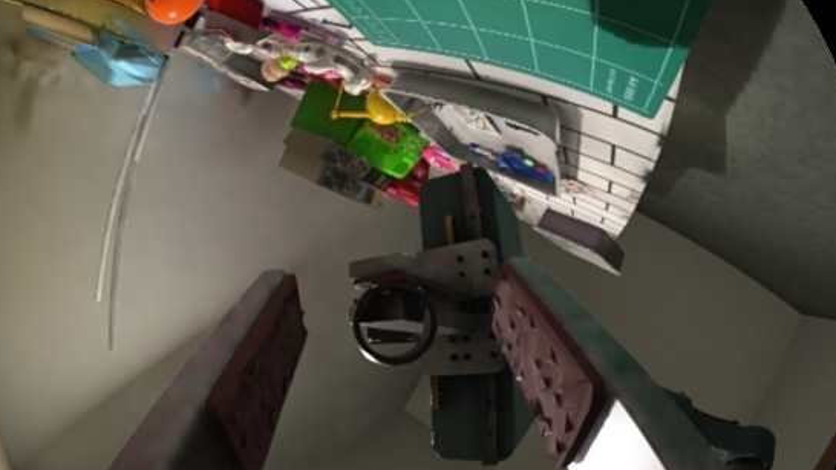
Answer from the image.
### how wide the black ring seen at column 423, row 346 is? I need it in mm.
22

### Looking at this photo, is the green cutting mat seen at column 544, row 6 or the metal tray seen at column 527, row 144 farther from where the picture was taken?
metal tray

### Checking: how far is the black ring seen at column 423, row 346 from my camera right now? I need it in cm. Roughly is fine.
9

